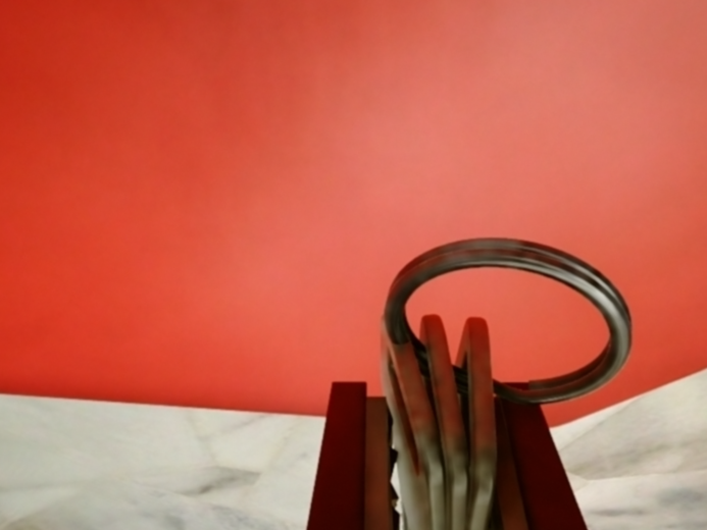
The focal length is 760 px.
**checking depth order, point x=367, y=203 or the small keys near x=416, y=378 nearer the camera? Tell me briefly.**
Closer: the small keys near x=416, y=378

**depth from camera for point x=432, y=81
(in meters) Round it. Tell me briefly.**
Looks like 0.11 m.

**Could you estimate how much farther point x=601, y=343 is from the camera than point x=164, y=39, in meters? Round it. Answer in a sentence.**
That's about 0.04 m.

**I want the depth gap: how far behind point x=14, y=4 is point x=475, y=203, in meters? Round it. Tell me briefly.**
Roughly 0.02 m farther from the camera.

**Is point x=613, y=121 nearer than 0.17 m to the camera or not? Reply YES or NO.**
YES

